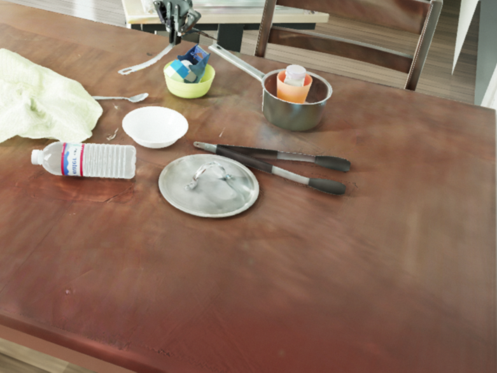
farther of the light green cloth and the chair located at 382,6:
The chair.
the clear water bottle located at 95,154 tip-to-tip length:
0.2 metres.
